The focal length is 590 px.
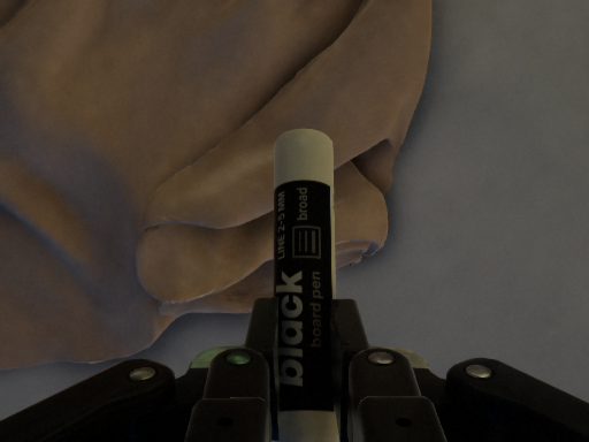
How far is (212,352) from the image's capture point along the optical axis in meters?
0.133

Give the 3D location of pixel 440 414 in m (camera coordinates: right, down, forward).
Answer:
(0.027, 0.036, 0.109)

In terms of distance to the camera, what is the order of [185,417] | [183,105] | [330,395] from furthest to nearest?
[183,105]
[330,395]
[185,417]

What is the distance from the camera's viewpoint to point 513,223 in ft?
0.879

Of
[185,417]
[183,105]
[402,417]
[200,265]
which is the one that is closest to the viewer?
[402,417]

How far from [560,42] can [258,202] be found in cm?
16.2

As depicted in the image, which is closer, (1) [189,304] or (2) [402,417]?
(2) [402,417]

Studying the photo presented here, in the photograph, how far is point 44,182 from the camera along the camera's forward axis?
10.47 inches

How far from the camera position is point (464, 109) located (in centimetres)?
27.4

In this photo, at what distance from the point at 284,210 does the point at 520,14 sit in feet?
0.589

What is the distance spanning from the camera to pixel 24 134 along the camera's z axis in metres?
0.256

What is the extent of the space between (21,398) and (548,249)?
0.823ft

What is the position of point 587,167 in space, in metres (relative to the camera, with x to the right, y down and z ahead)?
(0.134, -0.024, 0.269)

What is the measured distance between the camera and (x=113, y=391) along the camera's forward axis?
106mm

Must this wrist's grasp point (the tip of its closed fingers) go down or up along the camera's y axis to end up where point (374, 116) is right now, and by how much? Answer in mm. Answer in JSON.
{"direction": "up", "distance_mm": 75}

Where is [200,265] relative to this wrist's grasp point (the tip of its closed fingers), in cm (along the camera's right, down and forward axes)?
(-4.1, -1.3, 7.4)

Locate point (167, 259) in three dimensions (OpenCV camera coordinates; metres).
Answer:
(-0.052, 0.016, 0.239)

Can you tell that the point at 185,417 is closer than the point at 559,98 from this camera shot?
Yes

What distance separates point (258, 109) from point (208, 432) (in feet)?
0.652

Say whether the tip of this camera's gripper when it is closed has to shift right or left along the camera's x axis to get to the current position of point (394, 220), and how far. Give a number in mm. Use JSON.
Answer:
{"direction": "right", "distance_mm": 43}

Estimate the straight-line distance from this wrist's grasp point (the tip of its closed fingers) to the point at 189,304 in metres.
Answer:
0.102

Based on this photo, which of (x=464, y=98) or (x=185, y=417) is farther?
(x=464, y=98)

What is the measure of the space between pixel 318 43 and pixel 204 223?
0.101 metres

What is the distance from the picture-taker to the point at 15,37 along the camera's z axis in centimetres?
25.6

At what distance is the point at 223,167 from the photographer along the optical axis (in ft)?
0.825

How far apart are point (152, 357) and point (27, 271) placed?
0.231 ft

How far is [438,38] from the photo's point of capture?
0.277 meters
